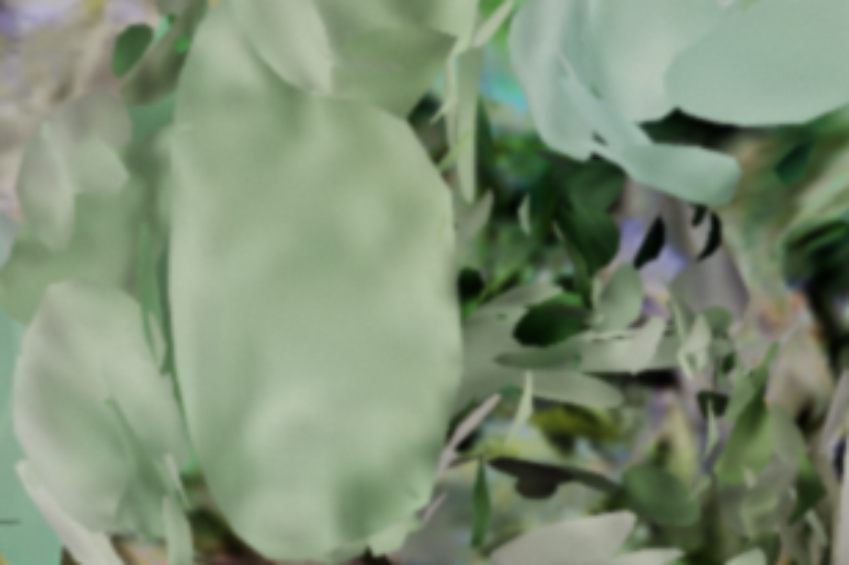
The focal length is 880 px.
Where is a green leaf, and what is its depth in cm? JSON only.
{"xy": [356, 227], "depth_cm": 16.2}
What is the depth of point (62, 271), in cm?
17.2
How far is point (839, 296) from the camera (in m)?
0.218
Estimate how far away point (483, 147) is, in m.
0.168
